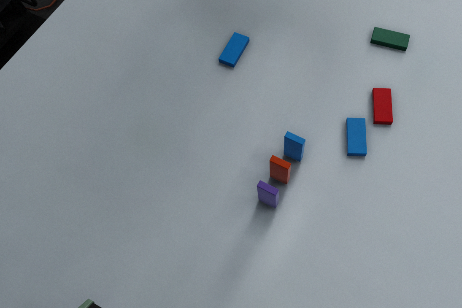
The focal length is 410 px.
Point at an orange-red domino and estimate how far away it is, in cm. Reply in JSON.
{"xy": [279, 173], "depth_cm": 41.3}
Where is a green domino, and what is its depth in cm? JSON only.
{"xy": [387, 40], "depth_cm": 49.4}
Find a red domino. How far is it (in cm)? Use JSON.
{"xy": [380, 98], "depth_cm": 46.4}
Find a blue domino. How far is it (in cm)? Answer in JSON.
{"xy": [297, 147], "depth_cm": 41.2}
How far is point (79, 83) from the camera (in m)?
0.486
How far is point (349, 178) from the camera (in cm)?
43.6
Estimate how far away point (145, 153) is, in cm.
45.0
